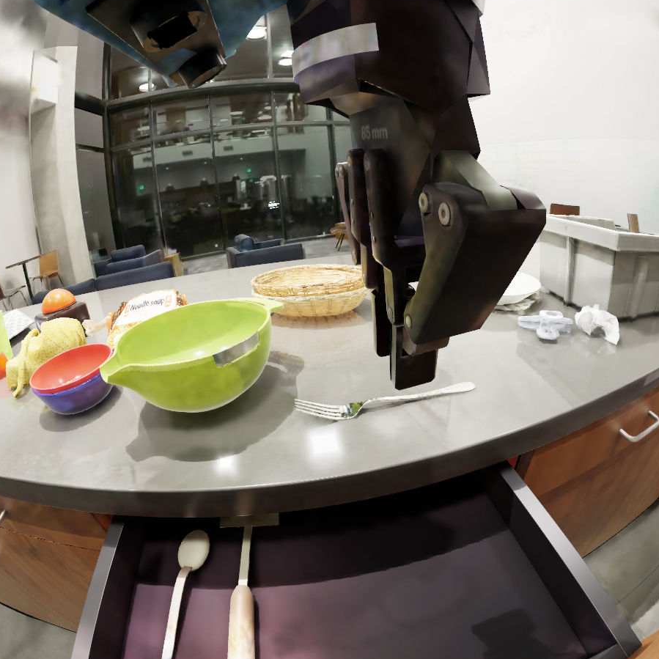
[request] Distance of the silver fork located at (459,388) from the lens in centimetres? Leave out the unit.
[reply] 35.5
[request] Which of the green bowl located at (188,346) and the blue bowl located at (79,401) is at the front, depth-wise?
[reply] blue bowl
[request] Please report the distance between the lens and pixel (470,613). I need it in centimetres. Leave out the unit.
[reply] 20.8
[request] Of pixel (56,340) and the utensil located at (244,611), which is a longer way from the camera?
[reply] pixel (56,340)
[request] What's the camera depth reading for the gray storage bin located at (631,288) in centimetres? Leave out the unit.
[reply] 41.8
